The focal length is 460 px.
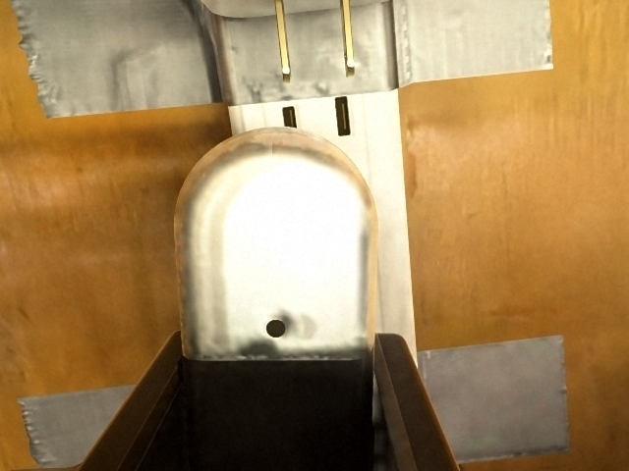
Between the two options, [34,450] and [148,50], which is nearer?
[148,50]

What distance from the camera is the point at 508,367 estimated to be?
15.5 cm

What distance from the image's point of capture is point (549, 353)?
15.4 centimetres

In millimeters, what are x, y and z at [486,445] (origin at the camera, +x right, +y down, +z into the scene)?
(61, 75, 162)

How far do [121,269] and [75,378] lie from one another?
44 millimetres

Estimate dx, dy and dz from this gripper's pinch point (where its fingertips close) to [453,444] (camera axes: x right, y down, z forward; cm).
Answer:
(5.4, 5.0, 8.9)

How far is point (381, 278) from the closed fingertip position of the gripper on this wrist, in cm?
5.2

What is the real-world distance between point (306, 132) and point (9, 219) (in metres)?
0.135

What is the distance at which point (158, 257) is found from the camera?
147mm

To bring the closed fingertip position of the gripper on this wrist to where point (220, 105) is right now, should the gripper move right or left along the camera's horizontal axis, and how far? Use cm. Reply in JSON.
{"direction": "left", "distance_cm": 2.4}

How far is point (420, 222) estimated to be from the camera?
0.144 m

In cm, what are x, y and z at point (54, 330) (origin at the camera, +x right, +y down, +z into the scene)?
(-8.7, 3.2, 15.3)

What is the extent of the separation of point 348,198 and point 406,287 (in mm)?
77

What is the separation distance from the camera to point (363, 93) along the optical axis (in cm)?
10.8

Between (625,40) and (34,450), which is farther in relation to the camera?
(34,450)

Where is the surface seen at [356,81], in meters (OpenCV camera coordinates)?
(0.010, -0.036, 0.107)

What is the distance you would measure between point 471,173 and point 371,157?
1.79 inches

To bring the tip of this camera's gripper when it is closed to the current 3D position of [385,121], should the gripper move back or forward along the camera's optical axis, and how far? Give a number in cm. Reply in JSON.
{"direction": "forward", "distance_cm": 3.6}

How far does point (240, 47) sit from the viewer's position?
0.346 feet

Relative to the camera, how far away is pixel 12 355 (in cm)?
15.5

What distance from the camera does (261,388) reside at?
0.052 m

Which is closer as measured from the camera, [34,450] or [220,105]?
[220,105]

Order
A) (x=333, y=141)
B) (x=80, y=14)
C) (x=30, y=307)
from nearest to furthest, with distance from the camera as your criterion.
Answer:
(x=333, y=141) → (x=80, y=14) → (x=30, y=307)

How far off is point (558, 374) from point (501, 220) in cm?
5.9

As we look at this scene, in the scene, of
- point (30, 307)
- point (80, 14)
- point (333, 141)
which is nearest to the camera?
point (333, 141)

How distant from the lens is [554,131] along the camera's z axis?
138 mm
